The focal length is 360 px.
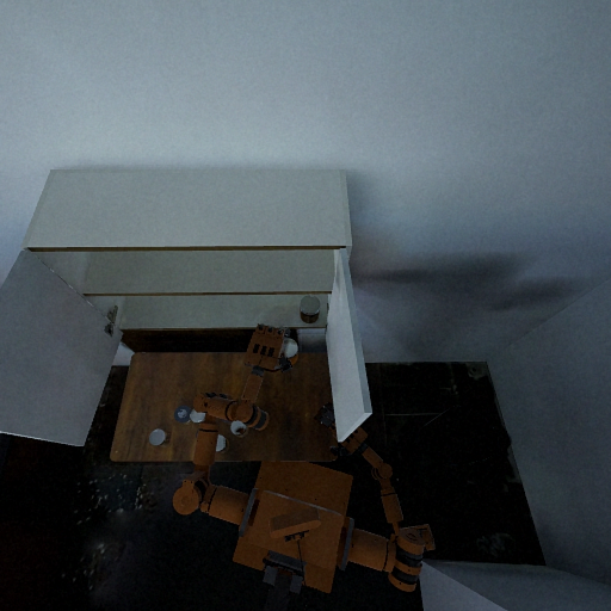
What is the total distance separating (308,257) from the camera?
1343 millimetres

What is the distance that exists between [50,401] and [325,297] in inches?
41.40

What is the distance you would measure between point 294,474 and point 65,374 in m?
1.554

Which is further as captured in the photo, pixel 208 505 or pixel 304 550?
pixel 208 505

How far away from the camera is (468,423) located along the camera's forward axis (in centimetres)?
266.4

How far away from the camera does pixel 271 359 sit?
1302 millimetres

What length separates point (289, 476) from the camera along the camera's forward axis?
90.04 inches

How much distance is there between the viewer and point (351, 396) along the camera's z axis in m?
0.988

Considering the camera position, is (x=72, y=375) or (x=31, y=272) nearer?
(x=31, y=272)

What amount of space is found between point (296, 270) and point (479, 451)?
2.125m

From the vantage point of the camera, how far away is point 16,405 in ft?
3.312

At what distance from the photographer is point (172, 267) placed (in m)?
1.313

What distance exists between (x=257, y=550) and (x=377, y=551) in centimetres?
115.8

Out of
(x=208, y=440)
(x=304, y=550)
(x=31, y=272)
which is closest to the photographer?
(x=31, y=272)

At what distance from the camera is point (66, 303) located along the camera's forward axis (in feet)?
3.840

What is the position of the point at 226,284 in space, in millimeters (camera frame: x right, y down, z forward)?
(-280, -74, 1287)

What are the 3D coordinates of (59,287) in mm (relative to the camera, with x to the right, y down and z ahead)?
(-763, -57, 1130)

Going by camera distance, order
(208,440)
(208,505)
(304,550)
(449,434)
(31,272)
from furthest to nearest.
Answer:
(449,434) → (208,440) → (208,505) → (304,550) → (31,272)

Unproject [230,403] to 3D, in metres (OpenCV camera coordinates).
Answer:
(-0.270, 0.356, 1.319)

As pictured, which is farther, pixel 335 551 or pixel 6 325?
pixel 335 551

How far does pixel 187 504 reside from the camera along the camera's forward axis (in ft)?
4.197

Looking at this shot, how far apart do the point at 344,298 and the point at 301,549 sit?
866 mm

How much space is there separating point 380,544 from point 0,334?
1329 mm
